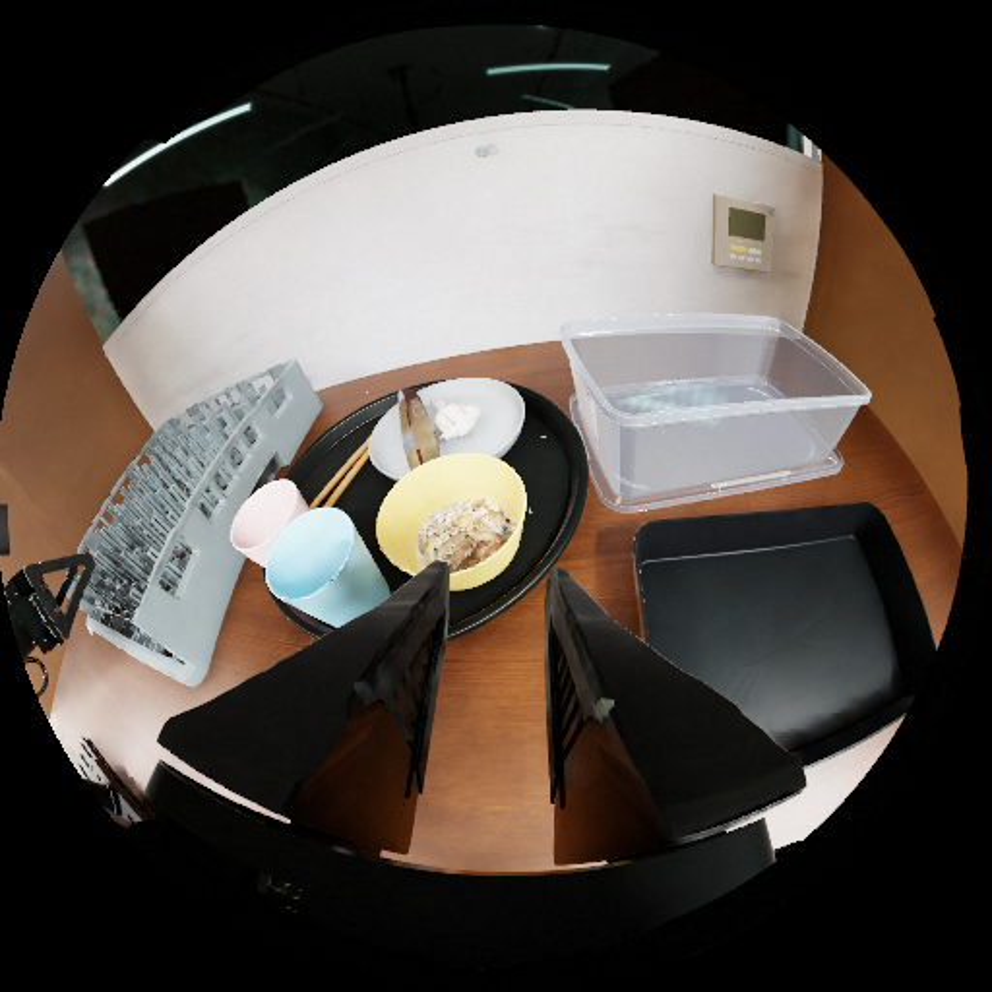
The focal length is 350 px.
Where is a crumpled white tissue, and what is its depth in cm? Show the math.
Position in the image: (446, 419)
Edge pixels: (437, 426), (480, 410)
Size in pixels = √((480 − 437)² + (426 − 410)²) = 46 px
Real size ≈ 5.1 cm
Distance = focal length × real size ÷ size in pixels = 350 × 5.1 ÷ 46 = 38.8 cm
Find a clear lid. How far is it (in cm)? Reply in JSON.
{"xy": [661, 498], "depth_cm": 29.0}
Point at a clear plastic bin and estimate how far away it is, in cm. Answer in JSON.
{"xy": [653, 415], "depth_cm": 20.6}
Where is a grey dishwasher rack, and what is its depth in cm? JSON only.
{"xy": [283, 409], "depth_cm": 43.6}
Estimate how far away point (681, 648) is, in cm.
20.0
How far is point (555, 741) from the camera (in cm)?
6.6
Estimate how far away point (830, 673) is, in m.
0.146
